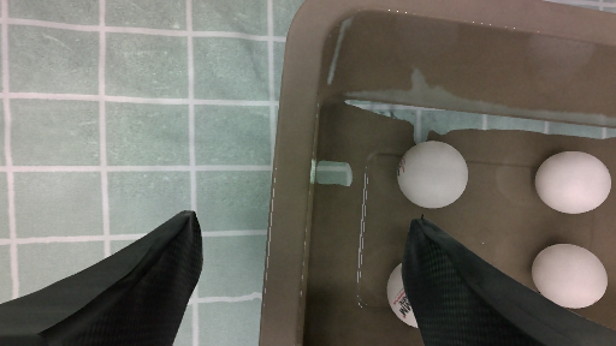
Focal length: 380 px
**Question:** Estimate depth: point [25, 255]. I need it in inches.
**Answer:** Roughly 8.2 inches

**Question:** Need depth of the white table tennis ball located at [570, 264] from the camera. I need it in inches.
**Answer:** Roughly 9.1 inches

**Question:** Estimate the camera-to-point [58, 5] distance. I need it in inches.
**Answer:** Roughly 8.2 inches

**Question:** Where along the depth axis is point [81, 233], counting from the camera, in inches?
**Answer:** Roughly 8.4 inches

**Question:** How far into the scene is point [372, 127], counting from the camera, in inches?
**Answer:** Roughly 9.5 inches

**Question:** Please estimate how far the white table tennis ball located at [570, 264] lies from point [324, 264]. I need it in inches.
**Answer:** Roughly 5.9 inches

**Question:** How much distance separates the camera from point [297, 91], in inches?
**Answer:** Roughly 5.6 inches

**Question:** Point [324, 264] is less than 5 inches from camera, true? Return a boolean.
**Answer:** False

